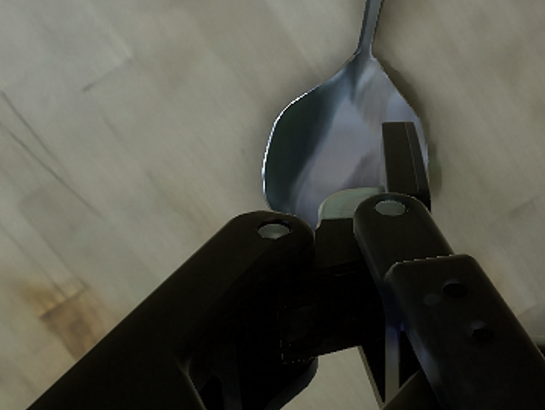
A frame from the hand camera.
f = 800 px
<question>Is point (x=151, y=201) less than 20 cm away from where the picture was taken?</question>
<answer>no</answer>
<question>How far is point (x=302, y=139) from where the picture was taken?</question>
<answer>around 27.0 cm</answer>
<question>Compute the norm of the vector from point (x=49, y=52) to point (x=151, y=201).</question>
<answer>around 6.3 cm</answer>
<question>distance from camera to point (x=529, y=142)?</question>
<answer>around 28.2 cm</answer>
